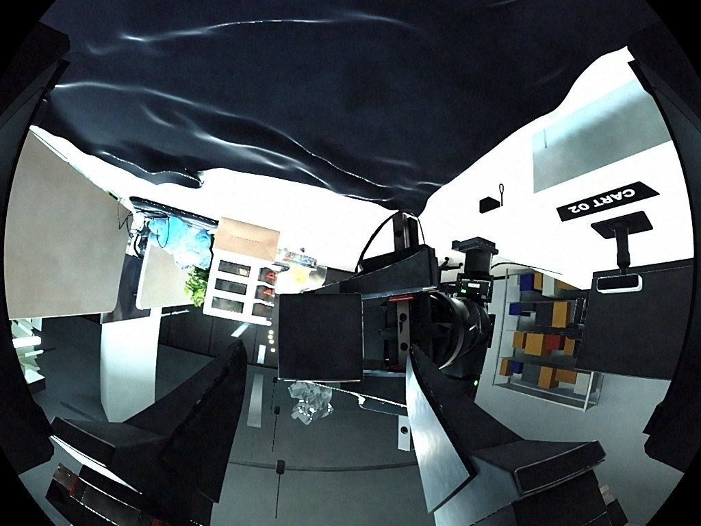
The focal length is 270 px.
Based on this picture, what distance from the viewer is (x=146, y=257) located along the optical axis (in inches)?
33.33

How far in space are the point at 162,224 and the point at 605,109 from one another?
1090 mm

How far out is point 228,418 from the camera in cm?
7.8

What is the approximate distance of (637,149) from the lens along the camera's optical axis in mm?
239

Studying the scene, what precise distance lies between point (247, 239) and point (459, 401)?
0.695m

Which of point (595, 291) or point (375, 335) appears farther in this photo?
point (595, 291)

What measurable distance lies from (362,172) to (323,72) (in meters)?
0.157

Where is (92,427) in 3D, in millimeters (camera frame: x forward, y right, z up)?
(36, -63, -40)

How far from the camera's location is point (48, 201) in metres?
0.284

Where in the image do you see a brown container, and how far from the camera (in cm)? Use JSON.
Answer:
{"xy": [233, 232], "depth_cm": 67.0}

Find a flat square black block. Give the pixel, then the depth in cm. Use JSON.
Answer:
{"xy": [326, 350], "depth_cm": 11.4}

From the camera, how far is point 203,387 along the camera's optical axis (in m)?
0.071

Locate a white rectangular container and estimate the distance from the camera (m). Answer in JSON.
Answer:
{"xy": [246, 296], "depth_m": 0.733}

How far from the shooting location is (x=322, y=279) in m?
1.254

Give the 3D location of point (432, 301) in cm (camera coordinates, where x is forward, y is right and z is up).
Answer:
(18.7, 5.8, -2.8)

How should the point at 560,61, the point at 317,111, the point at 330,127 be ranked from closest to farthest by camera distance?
the point at 560,61 < the point at 317,111 < the point at 330,127

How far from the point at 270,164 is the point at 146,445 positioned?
0.365 m

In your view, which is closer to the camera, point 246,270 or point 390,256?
point 390,256

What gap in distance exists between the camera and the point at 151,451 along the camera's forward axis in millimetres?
42

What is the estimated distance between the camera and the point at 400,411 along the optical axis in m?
0.152
